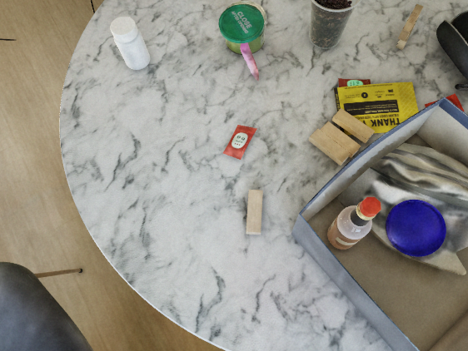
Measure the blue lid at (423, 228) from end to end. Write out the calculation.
Physical size ≈ 8.7 cm
Endpoints: (385, 228), (446, 228)
Apparent size = 446 - 385 = 61 px
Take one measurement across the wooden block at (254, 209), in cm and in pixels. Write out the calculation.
Physical size ≈ 7.8 cm
Endpoints: (253, 234), (256, 189)
Apparent size = √((256 - 253)² + (234 - 189)²) = 45 px
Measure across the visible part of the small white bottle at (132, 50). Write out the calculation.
Physical size ≈ 4.9 cm
Endpoints: (122, 55), (145, 46)
Apparent size = √((145 - 122)² + (55 - 46)²) = 25 px
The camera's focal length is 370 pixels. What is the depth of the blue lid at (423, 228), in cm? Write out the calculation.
Distance = focal length · physical size / apparent size = 370 · 8.7 / 61 = 52.8 cm
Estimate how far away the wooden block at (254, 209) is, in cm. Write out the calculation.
Distance = focal length · physical size / apparent size = 370 · 7.8 / 45 = 64.1 cm
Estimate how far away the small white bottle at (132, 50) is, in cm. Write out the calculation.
Distance = focal length · physical size / apparent size = 370 · 4.9 / 25 = 72.5 cm
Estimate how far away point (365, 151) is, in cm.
56.0
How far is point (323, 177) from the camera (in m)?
0.66
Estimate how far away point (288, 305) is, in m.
0.58
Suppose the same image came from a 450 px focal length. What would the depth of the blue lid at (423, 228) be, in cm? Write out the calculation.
Distance = focal length · physical size / apparent size = 450 · 8.7 / 61 = 64.2 cm
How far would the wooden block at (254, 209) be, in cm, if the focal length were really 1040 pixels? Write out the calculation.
Distance = focal length · physical size / apparent size = 1040 · 7.8 / 45 = 180.3 cm
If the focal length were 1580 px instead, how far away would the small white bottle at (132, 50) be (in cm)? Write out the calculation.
Distance = focal length · physical size / apparent size = 1580 · 4.9 / 25 = 309.7 cm
